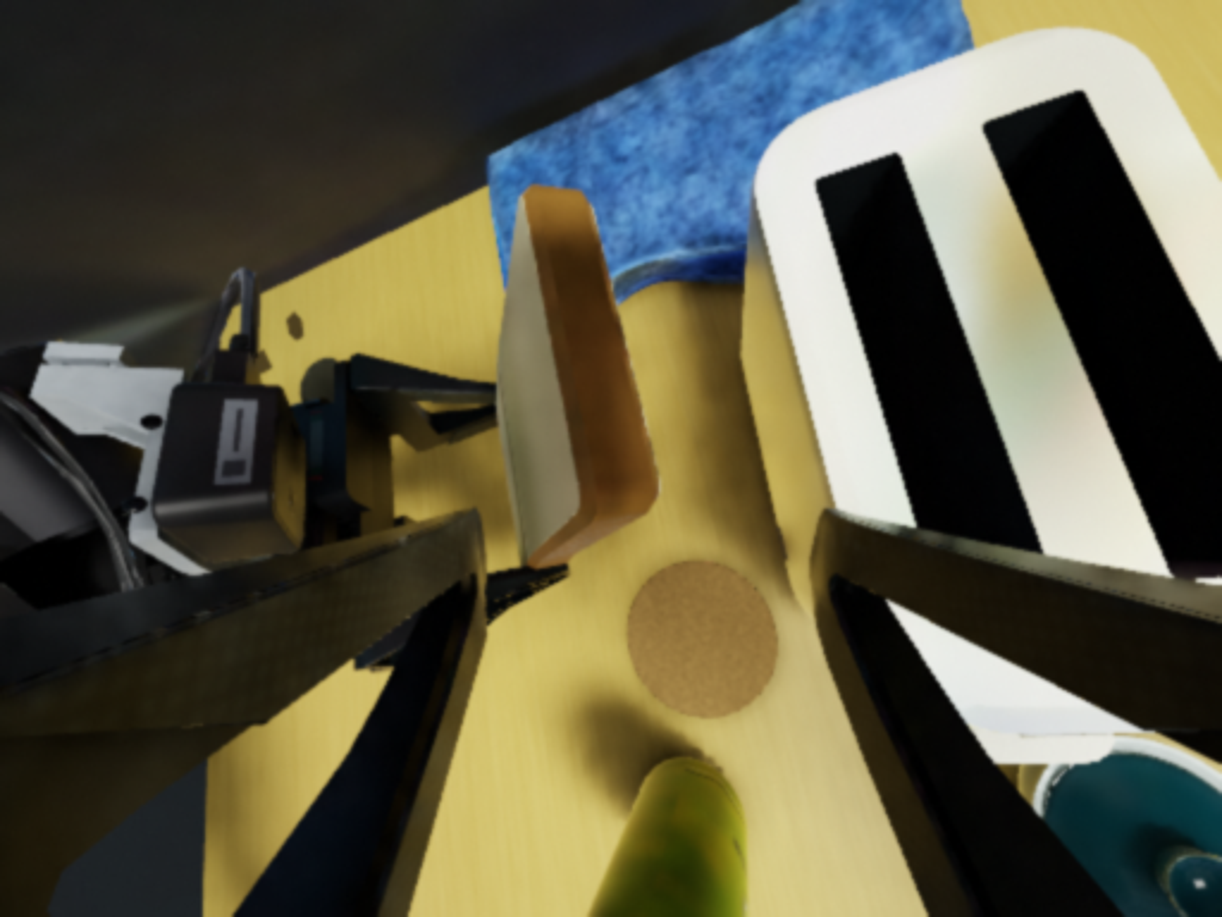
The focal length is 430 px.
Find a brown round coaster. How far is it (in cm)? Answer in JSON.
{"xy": [705, 641], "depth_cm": 29.0}
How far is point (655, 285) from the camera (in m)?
0.356
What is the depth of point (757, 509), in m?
0.300
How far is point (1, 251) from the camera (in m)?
0.317
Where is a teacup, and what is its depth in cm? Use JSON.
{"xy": [1175, 758], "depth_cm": 18.8}
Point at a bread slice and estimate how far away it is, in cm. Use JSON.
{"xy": [557, 416], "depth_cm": 10.6}
